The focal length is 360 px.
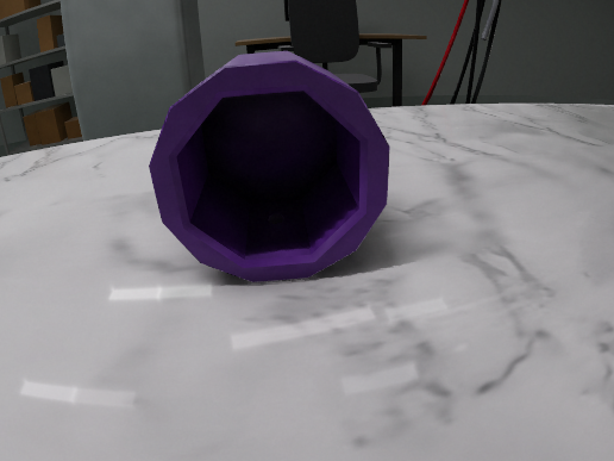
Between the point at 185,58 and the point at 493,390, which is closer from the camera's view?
the point at 493,390

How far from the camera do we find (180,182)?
0.063 metres

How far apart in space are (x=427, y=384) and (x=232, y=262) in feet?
0.143

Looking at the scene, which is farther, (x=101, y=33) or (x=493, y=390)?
(x=101, y=33)

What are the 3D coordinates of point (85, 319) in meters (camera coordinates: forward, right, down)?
(0.065, -0.046, 0.020)

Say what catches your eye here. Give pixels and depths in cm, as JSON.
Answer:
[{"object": "cap", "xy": [307, 150], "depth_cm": 9.0}]

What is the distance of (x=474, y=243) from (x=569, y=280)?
0.026 m

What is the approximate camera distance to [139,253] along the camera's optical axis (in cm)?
8.6

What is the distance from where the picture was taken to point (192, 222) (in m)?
0.069

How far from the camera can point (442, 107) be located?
20.8cm

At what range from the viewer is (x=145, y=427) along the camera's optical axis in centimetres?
4.6

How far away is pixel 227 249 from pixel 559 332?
0.068 metres

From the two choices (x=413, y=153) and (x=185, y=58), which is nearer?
(x=413, y=153)

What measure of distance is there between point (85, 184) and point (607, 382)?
0.172 meters

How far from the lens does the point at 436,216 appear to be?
0.096 metres

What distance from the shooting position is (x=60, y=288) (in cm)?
7.3

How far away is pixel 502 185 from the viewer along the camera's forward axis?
0.110 metres

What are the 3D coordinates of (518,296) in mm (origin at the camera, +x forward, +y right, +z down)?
(66, 44, 15)
